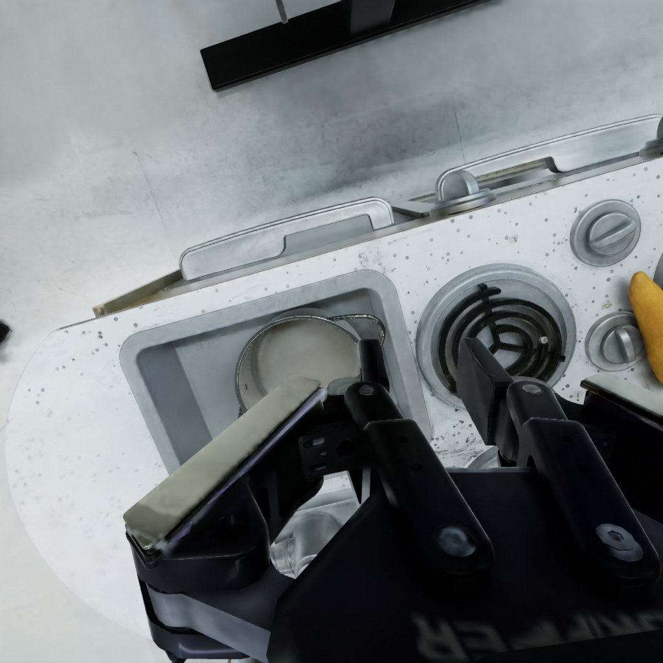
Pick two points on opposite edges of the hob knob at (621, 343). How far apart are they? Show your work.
Real size ~ 3.5 cm
Edges: (612, 363), (631, 325)
Apparent size = sqrt((631 - 612)**2 + (363 - 325)**2) = 42 px
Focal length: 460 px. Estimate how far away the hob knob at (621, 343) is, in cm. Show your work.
Distance = focal length * real size / apparent size = 460 * 3.5 / 42 = 38.3 cm
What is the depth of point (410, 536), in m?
0.075
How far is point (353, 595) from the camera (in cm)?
7.0
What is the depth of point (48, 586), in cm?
120.6
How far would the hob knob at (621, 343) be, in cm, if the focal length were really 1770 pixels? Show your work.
Distance = focal length * real size / apparent size = 1770 * 3.5 / 42 = 147.5 cm
